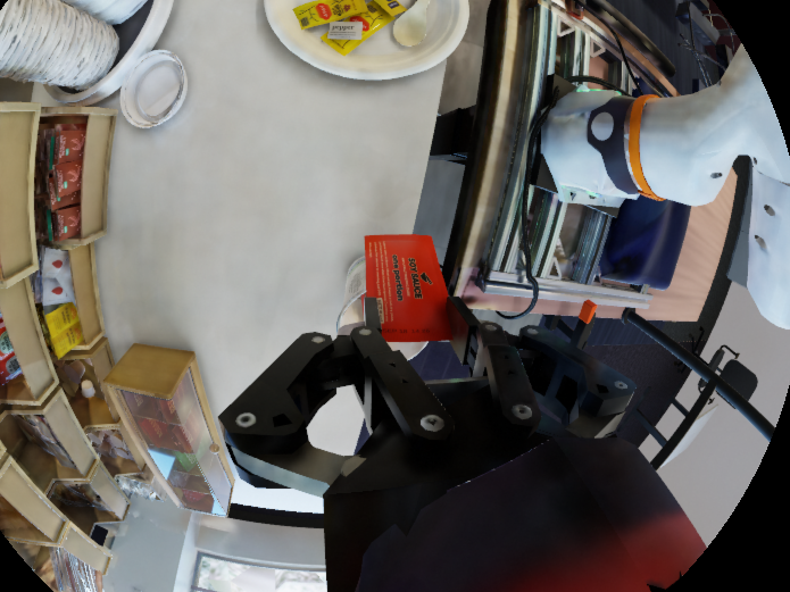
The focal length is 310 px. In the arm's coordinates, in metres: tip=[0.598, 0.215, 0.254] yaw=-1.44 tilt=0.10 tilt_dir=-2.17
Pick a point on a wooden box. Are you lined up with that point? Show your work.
Wooden box: at (157, 409)
Going straight down, the gripper lands at: (369, 230)
Gap right in the image ≈ -0.278 m
Gap up in the image ≈ -0.196 m
Image right, in the arm's axes = (cos(yaw), sin(yaw)) = (cos(-1.44), sin(-1.44)) = (0.130, -0.991)
Image up, in the arm's axes = (-sin(yaw), cos(yaw)) = (0.991, 0.130)
Move = gap right × image right + gap up × image up = -0.278 × (0.130, -0.991) + (-0.196) × (0.991, 0.130) = (-0.230, 0.250) m
Goal = tip + move = (0.598, 0.215) + (-0.230, 0.250) = (0.368, 0.465) m
Length of the move = √((-0.230)² + 0.250²) = 0.340 m
Lined up (within 0.02 m)? 0.340 ≥ 0.02, so no
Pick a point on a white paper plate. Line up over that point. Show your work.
White paper plate: at (387, 57)
Going straight down, the gripper lands at: (369, 230)
Gap right in the image ≈ 0.016 m
Gap up in the image ≈ 0.198 m
Image right, in the arm's axes = (cos(yaw), sin(yaw)) = (cos(-1.44), sin(-1.44)) = (0.130, -0.991)
Image up, in the arm's axes = (-sin(yaw), cos(yaw)) = (0.991, 0.130)
Move = gap right × image right + gap up × image up = 0.016 × (0.130, -0.991) + 0.198 × (0.991, 0.130) = (0.198, 0.010) m
Goal = tip + move = (0.598, 0.215) + (0.198, 0.010) = (0.796, 0.225) m
Length of the move = √(0.198² + 0.010²) = 0.198 m
Lined up before the move (within 0.02 m)? 0.198 ≥ 0.02, so no
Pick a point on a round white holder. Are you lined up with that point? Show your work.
Round white holder: at (142, 42)
Going straight down, the gripper lands at: (369, 230)
Gap right in the image ≈ -0.257 m
Gap up in the image ≈ 0.239 m
Image right, in the arm's axes = (cos(yaw), sin(yaw)) = (cos(-1.44), sin(-1.44)) = (0.130, -0.991)
Image up, in the arm's axes = (-sin(yaw), cos(yaw)) = (0.991, 0.130)
Move = gap right × image right + gap up × image up = -0.257 × (0.130, -0.991) + 0.239 × (0.991, 0.130) = (0.203, 0.286) m
Goal = tip + move = (0.598, 0.215) + (0.203, 0.286) = (0.801, 0.501) m
Length of the move = √(0.203² + 0.286²) = 0.351 m
Lined up (within 0.02 m)? 0.351 ≥ 0.02, so no
